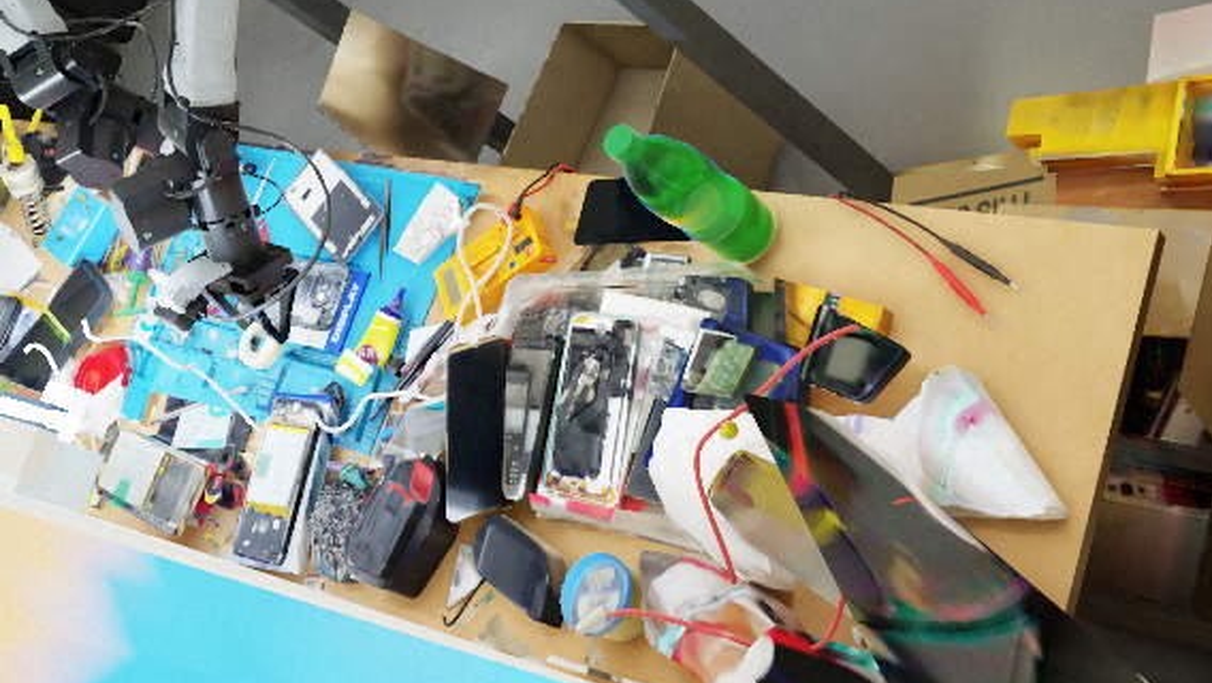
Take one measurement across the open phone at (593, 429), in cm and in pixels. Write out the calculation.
Real span ≈ 17.4 cm
Endpoints: (580, 501), (615, 316)
Span in pixels = √((615 − 580)² + (501 − 316)²) = 188 px
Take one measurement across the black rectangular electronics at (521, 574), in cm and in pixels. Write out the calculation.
Real span ≈ 5.9 cm
Endpoints: (505, 595), (547, 544)
Span in pixels = √((547 − 505)² + (595 − 544)²) = 66 px
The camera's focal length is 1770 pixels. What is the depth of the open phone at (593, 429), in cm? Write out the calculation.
Distance from the camera = focal length × real span / span in pixels = 1770 × 17.4 / 188 = 163.8 cm
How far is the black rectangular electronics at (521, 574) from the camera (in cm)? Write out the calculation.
Distance from the camera = focal length × real span / span in pixels = 1770 × 5.9 / 66 = 158.2 cm
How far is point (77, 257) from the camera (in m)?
2.18
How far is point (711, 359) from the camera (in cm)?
153.8
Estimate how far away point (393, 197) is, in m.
1.94
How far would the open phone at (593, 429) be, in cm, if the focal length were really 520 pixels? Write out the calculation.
Distance from the camera = focal length × real span / span in pixels = 520 × 17.4 / 188 = 48.1 cm
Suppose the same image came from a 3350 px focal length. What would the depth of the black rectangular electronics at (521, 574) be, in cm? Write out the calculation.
Distance from the camera = focal length × real span / span in pixels = 3350 × 5.9 / 66 = 299.5 cm
